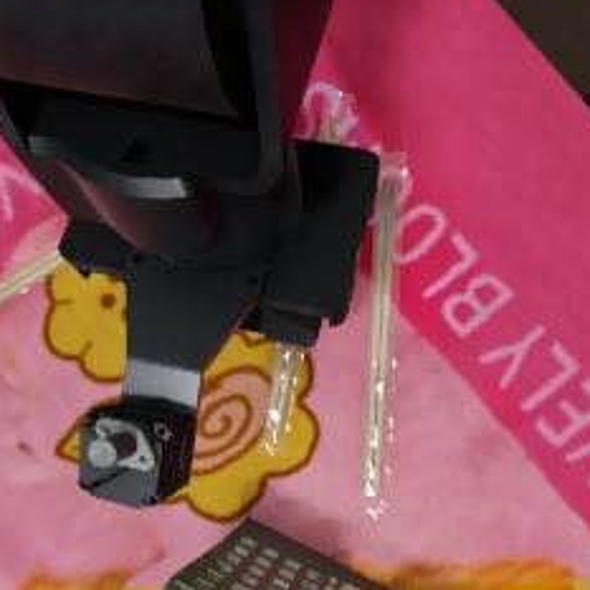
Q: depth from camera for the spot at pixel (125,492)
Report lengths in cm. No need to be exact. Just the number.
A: 14
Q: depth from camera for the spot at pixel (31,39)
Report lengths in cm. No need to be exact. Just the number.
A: 11
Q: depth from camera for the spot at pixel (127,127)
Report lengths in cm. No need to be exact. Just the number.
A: 14
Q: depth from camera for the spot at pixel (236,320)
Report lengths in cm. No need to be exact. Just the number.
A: 16
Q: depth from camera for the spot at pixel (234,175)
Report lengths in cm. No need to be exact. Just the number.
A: 13
